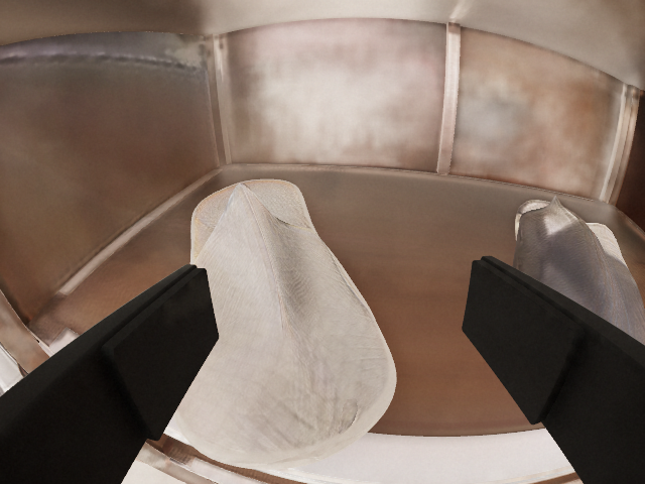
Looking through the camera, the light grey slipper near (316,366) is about 10.4 centimeters away.
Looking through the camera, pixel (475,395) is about 11.5 centimeters away.
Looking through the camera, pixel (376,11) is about 27.2 centimeters away.
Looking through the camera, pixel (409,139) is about 39.5 centimeters away.
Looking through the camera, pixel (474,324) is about 6.7 centimeters away.
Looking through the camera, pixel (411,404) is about 11.7 centimeters away.
